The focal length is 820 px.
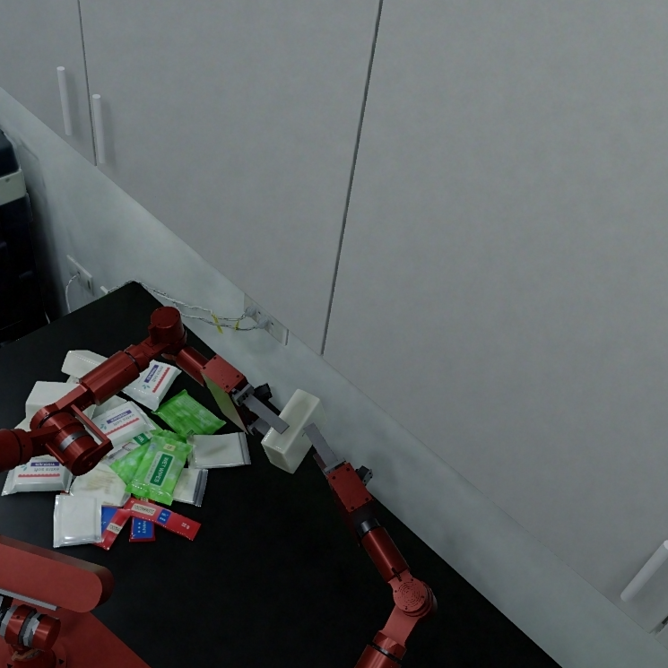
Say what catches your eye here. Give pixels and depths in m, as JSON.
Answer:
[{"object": "green wipes pack", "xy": [160, 488], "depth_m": 1.635}, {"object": "white flat packet", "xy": [207, 446], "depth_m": 1.723}]

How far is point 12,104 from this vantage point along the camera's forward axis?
2.088 m

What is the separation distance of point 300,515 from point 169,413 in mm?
362

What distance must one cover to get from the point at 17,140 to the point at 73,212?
0.839 ft

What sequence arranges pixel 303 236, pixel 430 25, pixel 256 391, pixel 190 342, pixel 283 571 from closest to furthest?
pixel 430 25
pixel 303 236
pixel 256 391
pixel 283 571
pixel 190 342

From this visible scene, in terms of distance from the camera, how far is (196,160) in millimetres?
981

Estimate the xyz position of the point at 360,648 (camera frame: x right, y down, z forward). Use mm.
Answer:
(49, 568, 1488)

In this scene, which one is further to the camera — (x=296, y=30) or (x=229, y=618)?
(x=229, y=618)

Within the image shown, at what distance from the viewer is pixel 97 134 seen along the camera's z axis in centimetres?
109.3

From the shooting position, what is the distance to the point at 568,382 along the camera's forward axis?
71.6 cm

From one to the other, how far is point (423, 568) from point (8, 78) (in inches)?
44.63

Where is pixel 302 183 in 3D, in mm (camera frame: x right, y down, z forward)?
(-32, -156, 855)

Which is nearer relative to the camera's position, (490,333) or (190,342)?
(490,333)

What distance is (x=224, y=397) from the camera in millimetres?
1444

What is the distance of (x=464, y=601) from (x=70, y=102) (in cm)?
111.8

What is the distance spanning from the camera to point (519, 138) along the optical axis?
63.3cm

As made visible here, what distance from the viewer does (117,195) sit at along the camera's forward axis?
190.2 centimetres

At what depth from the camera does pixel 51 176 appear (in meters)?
2.123
